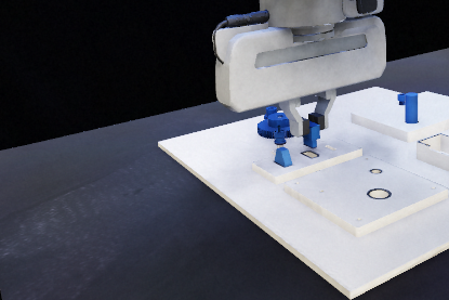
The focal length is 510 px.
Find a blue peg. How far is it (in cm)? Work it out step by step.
Location: (409, 108)
Opposite edges: (411, 93), (411, 123)
Apparent size = 123 - 93 = 30 px
Actual size ~ 3.8 cm
Distance = focal length * actual size / apparent size = 510 * 3.8 / 30 = 64.6 cm
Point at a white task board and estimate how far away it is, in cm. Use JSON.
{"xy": [332, 209], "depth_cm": 43.9}
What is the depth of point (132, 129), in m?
0.74
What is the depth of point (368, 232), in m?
0.41
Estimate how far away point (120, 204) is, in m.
0.51
